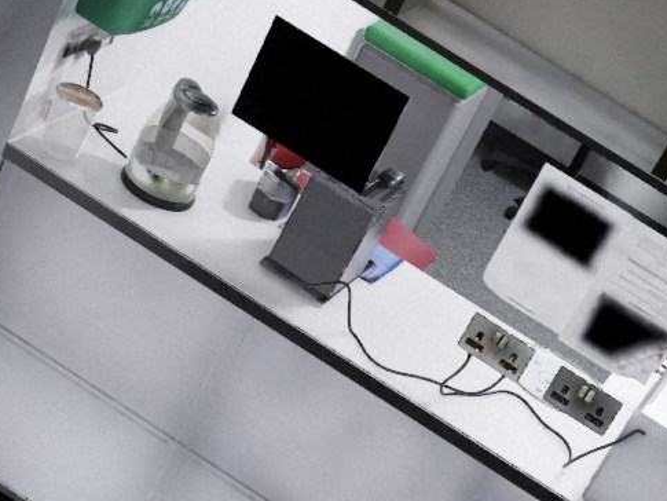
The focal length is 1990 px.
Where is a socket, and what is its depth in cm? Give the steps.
Position in the image: (491, 353)
Opposite edges: (466, 328), (526, 366)
Span in the image = sqrt((526 - 466)^2 + (366 - 328)^2) = 71 px
Actual span: about 14.5 cm
Depth = focal length * actual span / span in the image = 1990 * 14.5 / 71 = 406.4 cm
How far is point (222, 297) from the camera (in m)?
4.237
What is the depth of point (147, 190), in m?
4.321
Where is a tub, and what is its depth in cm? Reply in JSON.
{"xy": [65, 138], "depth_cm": 428.4}
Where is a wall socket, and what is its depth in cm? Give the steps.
Position in the image: (590, 416)
Opposite edges: (551, 381), (613, 420)
Span in the image = sqrt((613 - 551)^2 + (420 - 381)^2) = 73 px
Actual span: about 14.6 cm
Depth = focal length * actual span / span in the image = 1990 * 14.6 / 73 = 398.0 cm
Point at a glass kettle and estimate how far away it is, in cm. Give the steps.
Position in the image: (153, 169)
Opposite edges: (148, 204), (203, 93)
Span in the image = sqrt((203 - 148)^2 + (204 - 93)^2) = 124 px
Actual span: about 26.4 cm
Depth = focal length * actual span / span in the image = 1990 * 26.4 / 124 = 423.7 cm
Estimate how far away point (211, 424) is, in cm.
436.9
